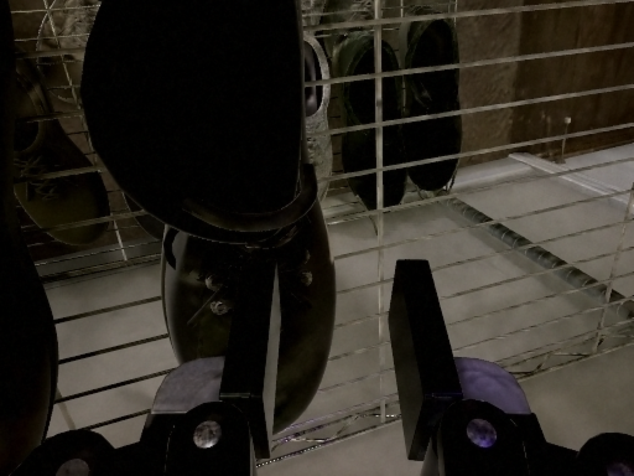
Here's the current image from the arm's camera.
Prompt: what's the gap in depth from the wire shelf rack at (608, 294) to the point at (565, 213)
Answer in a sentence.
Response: How much farther the point at (565, 213) is than the wire shelf rack at (608, 294) from the camera: 36.8 cm.

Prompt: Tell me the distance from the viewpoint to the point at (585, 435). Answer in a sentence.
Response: The depth at the point at (585, 435) is 43.6 cm.

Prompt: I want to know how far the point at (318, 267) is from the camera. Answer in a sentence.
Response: Seen from the camera, the point at (318, 267) lies at a depth of 25.0 cm.

